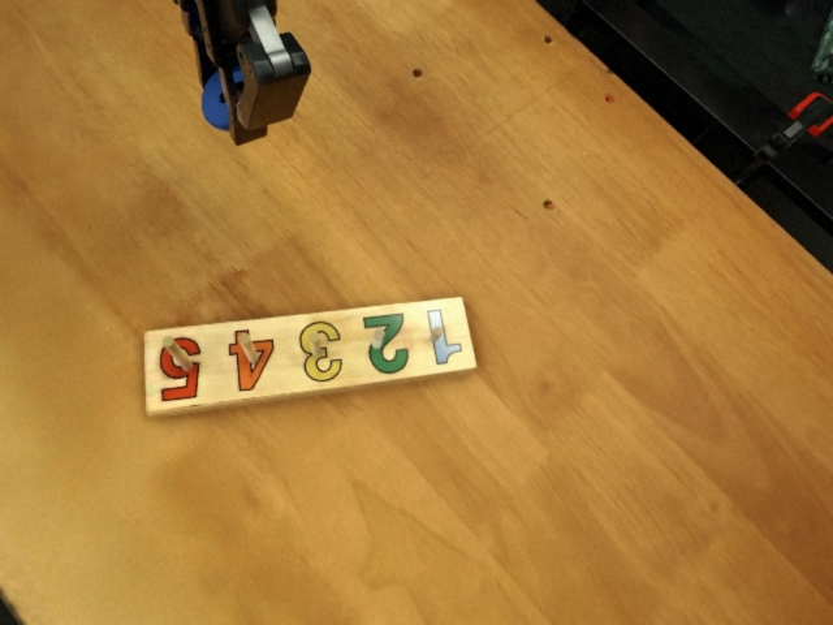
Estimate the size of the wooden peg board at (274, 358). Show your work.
True size ≈ 21.5 cm
Opposite edges: (144, 375), (469, 334)
Size in the image = √((469 - 144)² + (375 - 334)²) = 328 px
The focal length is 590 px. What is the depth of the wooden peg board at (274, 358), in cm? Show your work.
Depth = focal length × true size / size in the image = 590 × 21.5 / 328 = 38.7 cm
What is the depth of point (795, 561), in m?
0.407
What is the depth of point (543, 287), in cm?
45.2
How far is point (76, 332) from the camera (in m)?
0.388
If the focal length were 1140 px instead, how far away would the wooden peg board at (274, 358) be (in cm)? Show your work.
Depth = focal length × true size / size in the image = 1140 × 21.5 / 328 = 74.7 cm
